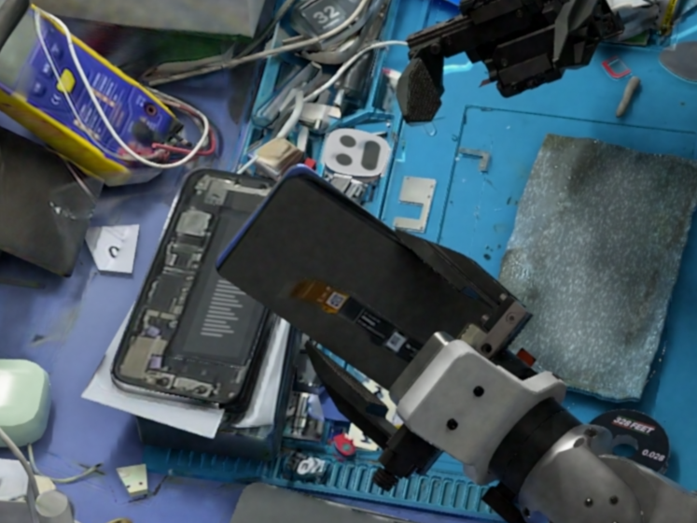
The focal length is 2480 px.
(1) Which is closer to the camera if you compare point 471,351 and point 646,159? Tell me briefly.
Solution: Point 471,351 is nearer the lens.
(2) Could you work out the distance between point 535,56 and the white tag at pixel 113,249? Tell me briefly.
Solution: Roughly 29 cm in a straight line.
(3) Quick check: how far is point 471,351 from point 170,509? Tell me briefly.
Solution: Approximately 27 cm.
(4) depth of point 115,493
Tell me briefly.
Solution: It's 136 cm away.
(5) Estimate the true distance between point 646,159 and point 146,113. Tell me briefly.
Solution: Straight line: 30 cm.
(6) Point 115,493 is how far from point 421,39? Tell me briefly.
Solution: Roughly 30 cm.
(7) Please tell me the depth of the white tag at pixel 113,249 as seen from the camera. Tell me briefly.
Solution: The camera is 146 cm from the white tag at pixel 113,249.
